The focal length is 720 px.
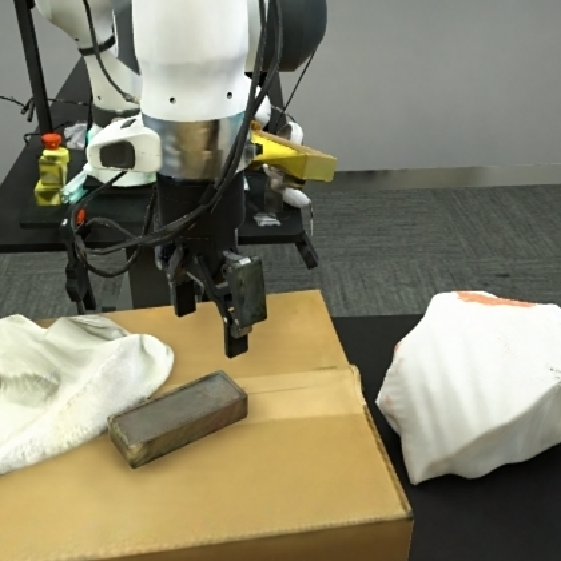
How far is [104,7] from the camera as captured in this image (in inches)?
46.20

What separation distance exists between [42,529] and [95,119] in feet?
2.871

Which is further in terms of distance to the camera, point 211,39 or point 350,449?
point 350,449

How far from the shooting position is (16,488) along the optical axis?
25.13 inches

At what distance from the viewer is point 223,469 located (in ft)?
2.173

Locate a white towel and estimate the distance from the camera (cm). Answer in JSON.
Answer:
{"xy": [64, 394], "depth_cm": 71.1}

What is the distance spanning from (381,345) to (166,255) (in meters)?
0.632

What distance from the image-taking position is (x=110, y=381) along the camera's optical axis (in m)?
0.727

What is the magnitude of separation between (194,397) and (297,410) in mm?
106

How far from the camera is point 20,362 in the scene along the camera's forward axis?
2.453 ft

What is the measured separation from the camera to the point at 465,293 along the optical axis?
1057 millimetres

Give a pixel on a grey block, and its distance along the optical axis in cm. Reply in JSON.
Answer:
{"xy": [201, 400], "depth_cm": 70.1}

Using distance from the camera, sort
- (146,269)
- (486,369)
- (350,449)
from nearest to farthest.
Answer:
(350,449), (486,369), (146,269)

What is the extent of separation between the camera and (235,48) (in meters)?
0.533

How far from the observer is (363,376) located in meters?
1.183

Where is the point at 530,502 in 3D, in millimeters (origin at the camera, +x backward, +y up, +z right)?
(-971, -296, 332)

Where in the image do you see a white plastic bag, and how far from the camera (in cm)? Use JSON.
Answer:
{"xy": [492, 408], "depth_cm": 92.7}

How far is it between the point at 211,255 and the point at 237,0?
0.202m

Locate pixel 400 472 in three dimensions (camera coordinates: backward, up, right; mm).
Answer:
(-1011, -268, 166)

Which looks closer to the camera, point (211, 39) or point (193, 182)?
point (211, 39)
